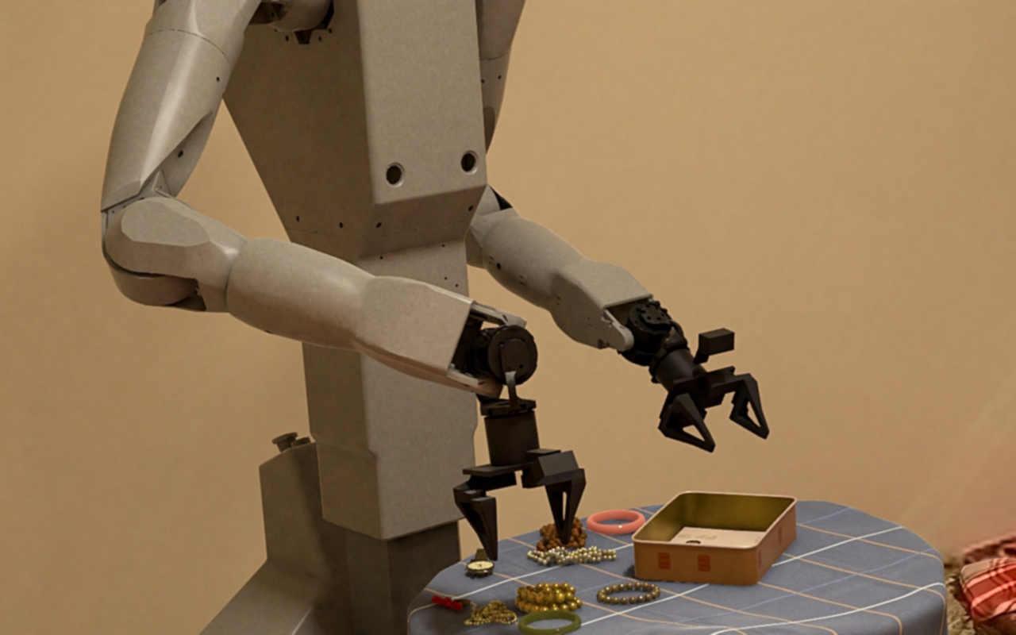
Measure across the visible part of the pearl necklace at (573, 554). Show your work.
Actual span ~ 11.2 cm
Opposite edges: (526, 556), (615, 554)
Apparent span = sqrt((615 - 526)**2 + (556 - 554)**2) = 89 px
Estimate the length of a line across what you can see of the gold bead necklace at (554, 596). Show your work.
Actual span ~ 7.0 cm
Opposite edges: (516, 598), (577, 596)
Apparent span = sqrt((577 - 516)**2 + (598 - 596)**2) = 61 px
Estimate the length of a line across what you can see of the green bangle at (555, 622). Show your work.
Actual span ~ 7.1 cm
Opposite edges: (518, 622), (581, 622)
Apparent span = 581 - 518 = 63 px
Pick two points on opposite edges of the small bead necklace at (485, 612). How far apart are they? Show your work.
Actual span ~ 4.8 cm
Opposite edges: (471, 613), (513, 612)
Apparent span = sqrt((513 - 471)**2 + (613 - 612)**2) = 42 px
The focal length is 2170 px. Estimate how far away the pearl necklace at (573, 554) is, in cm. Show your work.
Distance from the camera = focal length * actual span / apparent span = 2170 * 11.2 / 89 = 273.1 cm
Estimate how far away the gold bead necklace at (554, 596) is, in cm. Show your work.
Distance from the camera = focal length * actual span / apparent span = 2170 * 7.0 / 61 = 249.0 cm
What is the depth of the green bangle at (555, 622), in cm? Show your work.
Distance from the camera = focal length * actual span / apparent span = 2170 * 7.1 / 63 = 244.6 cm
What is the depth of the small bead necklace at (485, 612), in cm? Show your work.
Distance from the camera = focal length * actual span / apparent span = 2170 * 4.8 / 42 = 248.0 cm
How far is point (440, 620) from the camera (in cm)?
248.1
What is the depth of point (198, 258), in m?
2.444
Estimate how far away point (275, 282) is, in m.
2.417
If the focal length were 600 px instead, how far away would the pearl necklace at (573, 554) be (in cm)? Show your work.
Distance from the camera = focal length * actual span / apparent span = 600 * 11.2 / 89 = 75.5 cm
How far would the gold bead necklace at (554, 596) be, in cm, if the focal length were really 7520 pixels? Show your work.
Distance from the camera = focal length * actual span / apparent span = 7520 * 7.0 / 61 = 863.0 cm
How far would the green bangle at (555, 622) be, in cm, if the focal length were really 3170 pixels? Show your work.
Distance from the camera = focal length * actual span / apparent span = 3170 * 7.1 / 63 = 357.3 cm
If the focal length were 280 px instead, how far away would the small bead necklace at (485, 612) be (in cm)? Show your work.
Distance from the camera = focal length * actual span / apparent span = 280 * 4.8 / 42 = 32.0 cm
